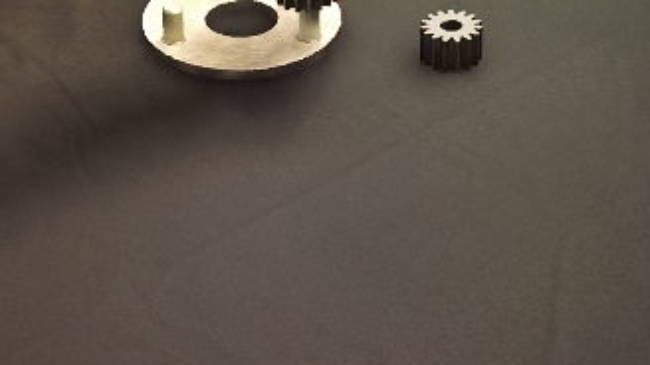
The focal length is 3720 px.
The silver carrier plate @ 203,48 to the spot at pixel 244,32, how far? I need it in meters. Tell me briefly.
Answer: 0.04 metres or so.
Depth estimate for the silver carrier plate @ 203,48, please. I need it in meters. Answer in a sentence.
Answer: That's 2.54 metres.
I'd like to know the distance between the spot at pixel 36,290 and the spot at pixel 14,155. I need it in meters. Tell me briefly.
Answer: 0.16 metres or so.
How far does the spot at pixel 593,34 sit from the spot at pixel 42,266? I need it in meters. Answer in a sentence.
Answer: It's about 0.46 metres.
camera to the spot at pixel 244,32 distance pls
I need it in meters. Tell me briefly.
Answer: Looks like 2.57 metres.
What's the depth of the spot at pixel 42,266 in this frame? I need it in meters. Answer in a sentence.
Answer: I'd estimate 2.33 metres.
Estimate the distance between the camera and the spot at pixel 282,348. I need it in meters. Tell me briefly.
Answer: Looks like 2.26 metres.
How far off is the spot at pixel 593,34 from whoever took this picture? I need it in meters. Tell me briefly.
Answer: 2.56 metres from the camera.
